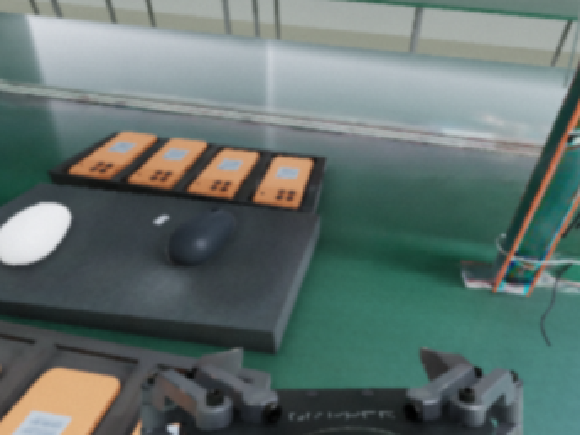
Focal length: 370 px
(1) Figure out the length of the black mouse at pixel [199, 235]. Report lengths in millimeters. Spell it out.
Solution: One hundred one millimetres.
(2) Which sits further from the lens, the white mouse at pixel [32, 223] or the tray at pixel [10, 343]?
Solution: The white mouse.
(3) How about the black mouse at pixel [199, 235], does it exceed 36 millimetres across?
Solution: Yes.
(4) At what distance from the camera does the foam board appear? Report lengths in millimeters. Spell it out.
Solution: Four hundred four millimetres.
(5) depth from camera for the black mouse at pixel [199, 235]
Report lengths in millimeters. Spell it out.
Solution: Four hundred fifty millimetres.
